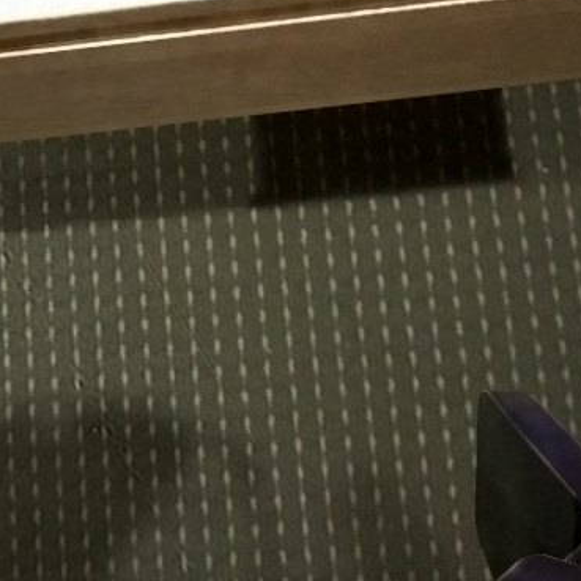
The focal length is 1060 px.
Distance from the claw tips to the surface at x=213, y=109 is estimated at 44.4 cm.
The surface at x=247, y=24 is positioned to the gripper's right.
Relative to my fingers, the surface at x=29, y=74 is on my left.
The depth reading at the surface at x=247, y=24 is 46.2 cm.
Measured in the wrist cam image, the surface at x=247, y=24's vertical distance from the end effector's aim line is 6.7 cm up.
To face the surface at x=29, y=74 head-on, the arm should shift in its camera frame up.
